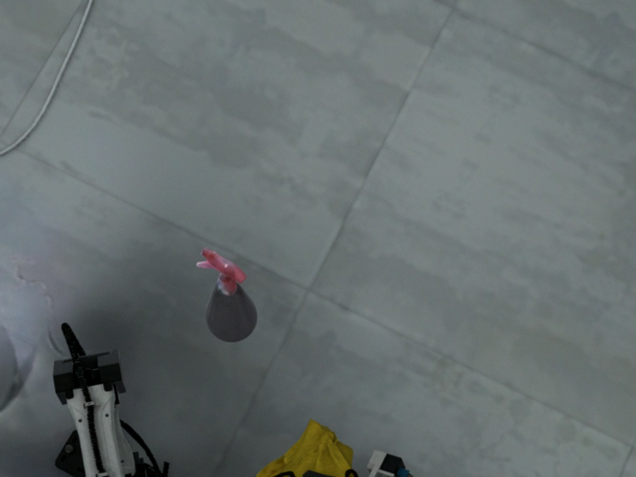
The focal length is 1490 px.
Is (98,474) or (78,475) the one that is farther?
(78,475)

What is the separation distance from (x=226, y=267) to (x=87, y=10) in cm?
64.5

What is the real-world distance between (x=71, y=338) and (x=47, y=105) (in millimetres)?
709

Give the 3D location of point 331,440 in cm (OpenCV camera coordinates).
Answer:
(2.0, 30.3, 223.8)

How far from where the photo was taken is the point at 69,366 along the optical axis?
6.700ft

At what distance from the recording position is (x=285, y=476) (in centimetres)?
223.4

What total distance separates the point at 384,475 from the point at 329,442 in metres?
0.11

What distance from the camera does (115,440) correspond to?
6.552 ft

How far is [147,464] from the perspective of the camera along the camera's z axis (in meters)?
2.31

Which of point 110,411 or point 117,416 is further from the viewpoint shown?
point 117,416

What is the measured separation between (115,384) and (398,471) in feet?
1.45

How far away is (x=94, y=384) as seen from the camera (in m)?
2.02

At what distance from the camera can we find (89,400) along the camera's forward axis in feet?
6.51

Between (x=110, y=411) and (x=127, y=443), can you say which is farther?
(x=127, y=443)

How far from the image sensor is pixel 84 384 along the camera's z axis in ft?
6.51

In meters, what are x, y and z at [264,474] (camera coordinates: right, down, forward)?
(-0.081, 0.357, 2.263)

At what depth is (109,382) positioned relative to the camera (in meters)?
2.00

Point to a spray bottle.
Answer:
(225,327)
